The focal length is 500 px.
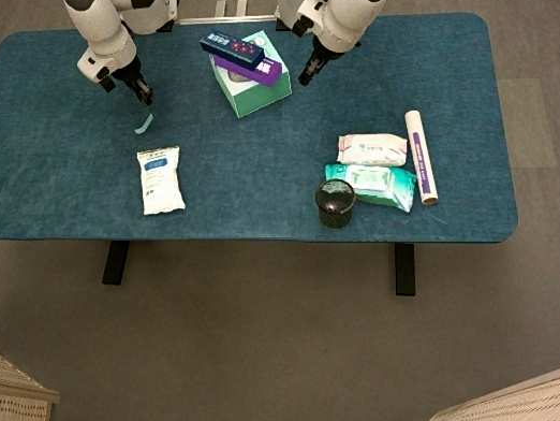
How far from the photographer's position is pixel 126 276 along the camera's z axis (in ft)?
6.653

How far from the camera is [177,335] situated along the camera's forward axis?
74.63 inches

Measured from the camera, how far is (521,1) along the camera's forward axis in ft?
7.813

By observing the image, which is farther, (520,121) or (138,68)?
(520,121)

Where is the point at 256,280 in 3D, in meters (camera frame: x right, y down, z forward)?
(-0.091, 0.276, 1.949)

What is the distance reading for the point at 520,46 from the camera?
2.270 meters

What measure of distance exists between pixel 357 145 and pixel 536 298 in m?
1.027

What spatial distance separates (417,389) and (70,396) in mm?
1267

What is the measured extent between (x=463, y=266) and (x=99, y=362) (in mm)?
1430

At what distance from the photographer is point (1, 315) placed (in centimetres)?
202.4

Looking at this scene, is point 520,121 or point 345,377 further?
point 520,121

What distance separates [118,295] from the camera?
6.547ft

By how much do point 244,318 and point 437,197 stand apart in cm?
98.7

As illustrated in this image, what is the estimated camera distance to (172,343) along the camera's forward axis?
1886 mm

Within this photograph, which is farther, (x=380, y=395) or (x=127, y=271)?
(x=127, y=271)

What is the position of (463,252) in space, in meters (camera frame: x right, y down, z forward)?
(0.703, 0.162, 1.892)

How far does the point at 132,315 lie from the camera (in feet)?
6.409
